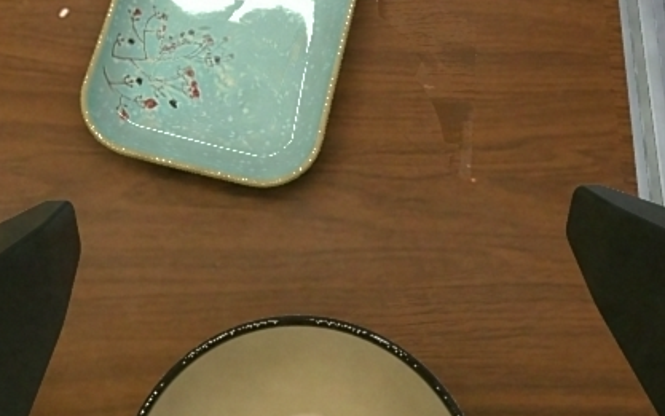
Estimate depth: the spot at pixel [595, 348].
0.374 meters
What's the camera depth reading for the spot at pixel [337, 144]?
0.381 meters
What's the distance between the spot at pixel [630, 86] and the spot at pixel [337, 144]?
0.206 meters
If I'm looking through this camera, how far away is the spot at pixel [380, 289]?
0.364 meters
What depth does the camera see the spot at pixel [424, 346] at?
0.360 meters
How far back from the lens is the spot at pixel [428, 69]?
0.401 meters
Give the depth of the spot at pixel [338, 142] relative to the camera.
0.381 meters
